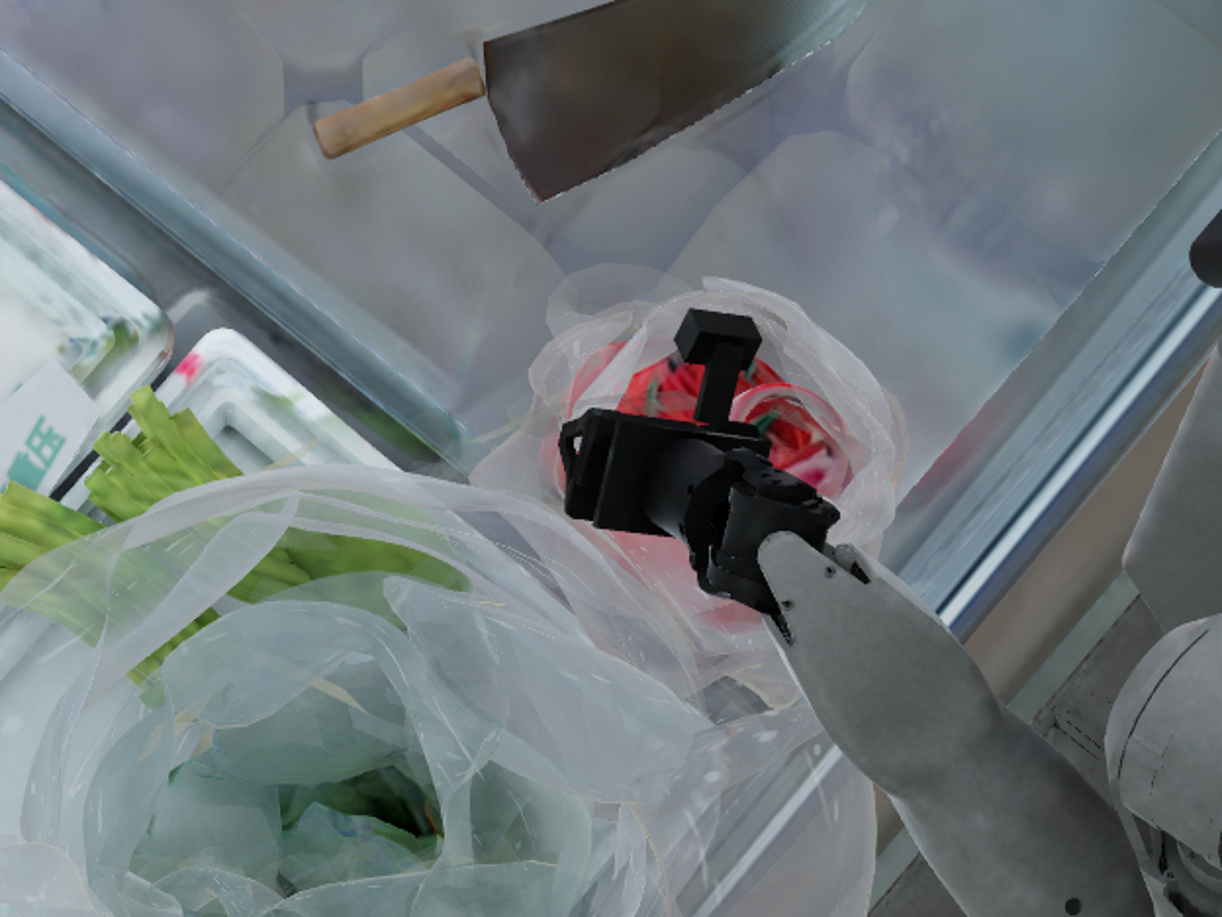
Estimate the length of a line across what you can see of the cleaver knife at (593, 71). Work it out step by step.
True span ≈ 10.8 cm
Edge pixels: (567, 15), (633, 158)
Span in the image = √((633 − 567)² + (158 − 15)²) = 157 px
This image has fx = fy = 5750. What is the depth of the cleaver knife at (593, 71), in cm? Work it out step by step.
Depth = focal length × true span / span in the image = 5750 × 10.8 / 157 = 395.5 cm
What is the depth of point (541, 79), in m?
3.774
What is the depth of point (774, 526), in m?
3.261
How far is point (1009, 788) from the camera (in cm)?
329.5
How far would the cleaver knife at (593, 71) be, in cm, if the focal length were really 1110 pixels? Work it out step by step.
Depth = focal length × true span / span in the image = 1110 × 10.8 / 157 = 76.4 cm
